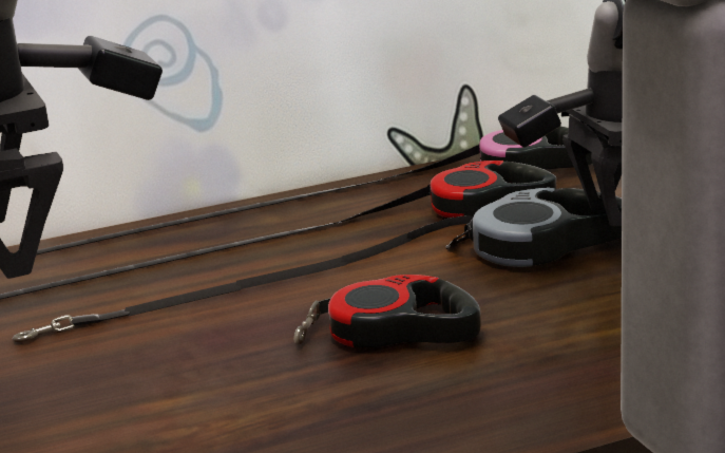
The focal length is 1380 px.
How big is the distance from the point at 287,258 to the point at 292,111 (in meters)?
0.217

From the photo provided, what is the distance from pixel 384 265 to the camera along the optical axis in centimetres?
130.0

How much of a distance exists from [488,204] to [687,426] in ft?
2.053

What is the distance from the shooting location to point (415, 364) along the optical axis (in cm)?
111.8

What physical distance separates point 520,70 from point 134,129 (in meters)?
0.441

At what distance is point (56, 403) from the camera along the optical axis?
1101 mm

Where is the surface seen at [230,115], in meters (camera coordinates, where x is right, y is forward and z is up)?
(-0.139, 1.464, 0.117)

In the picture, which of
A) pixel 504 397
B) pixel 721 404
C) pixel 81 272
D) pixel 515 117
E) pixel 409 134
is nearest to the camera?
pixel 721 404

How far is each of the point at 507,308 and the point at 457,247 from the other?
142 millimetres

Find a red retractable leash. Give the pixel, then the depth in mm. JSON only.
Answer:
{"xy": [395, 297], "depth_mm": 1159}

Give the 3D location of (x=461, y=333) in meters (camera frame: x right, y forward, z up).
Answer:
(0.081, 1.133, -0.087)

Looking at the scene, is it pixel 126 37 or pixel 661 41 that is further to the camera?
pixel 126 37

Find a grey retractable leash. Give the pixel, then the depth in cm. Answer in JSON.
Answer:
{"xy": [556, 228], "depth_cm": 126.2}

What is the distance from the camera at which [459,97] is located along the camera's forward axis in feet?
5.060

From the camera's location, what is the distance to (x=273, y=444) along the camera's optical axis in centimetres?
102.2

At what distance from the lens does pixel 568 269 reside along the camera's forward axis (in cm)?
126.3

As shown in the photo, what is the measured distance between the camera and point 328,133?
1505 millimetres

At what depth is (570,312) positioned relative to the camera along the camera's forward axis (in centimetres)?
118.5
